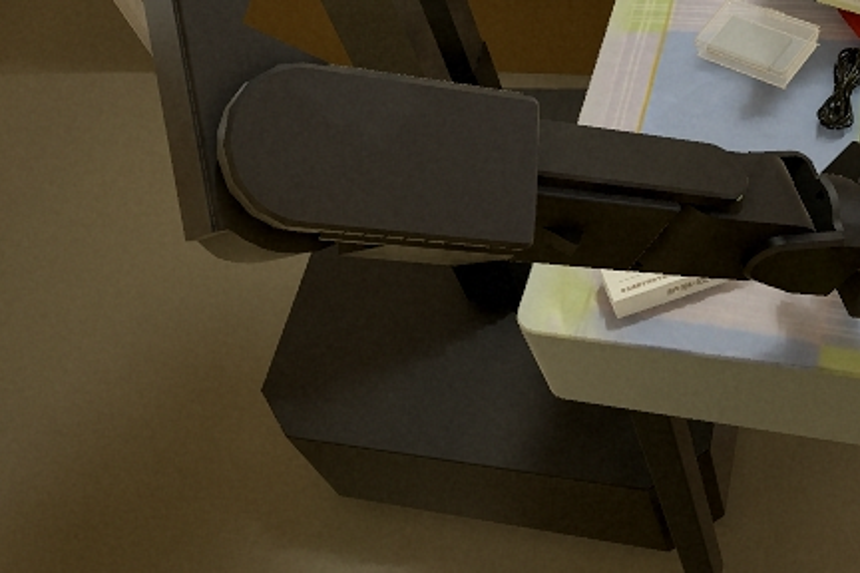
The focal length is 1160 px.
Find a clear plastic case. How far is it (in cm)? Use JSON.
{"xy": [761, 46], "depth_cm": 96.3}
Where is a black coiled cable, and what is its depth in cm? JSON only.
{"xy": [845, 86], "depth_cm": 93.0}
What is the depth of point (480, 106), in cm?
58.7
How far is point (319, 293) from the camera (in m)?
1.66
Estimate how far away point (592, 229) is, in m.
0.66
